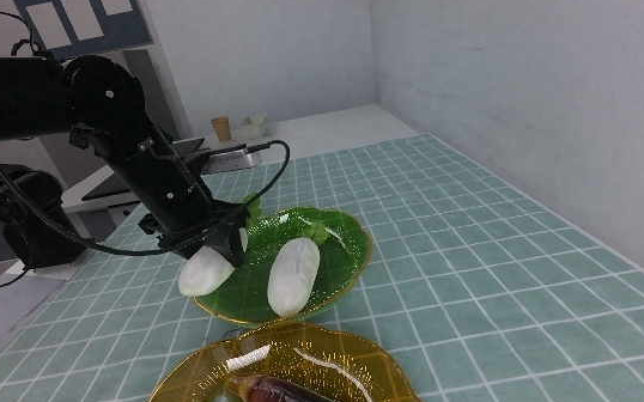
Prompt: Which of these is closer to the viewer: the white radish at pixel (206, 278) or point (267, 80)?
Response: white radish at pixel (206, 278)

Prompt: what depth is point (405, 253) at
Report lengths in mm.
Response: 446

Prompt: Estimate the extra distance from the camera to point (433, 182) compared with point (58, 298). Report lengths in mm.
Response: 150

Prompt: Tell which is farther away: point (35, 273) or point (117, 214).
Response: point (117, 214)

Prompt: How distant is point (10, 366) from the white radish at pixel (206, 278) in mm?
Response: 273

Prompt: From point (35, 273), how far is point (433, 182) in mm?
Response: 775

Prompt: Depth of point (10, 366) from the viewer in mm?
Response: 365

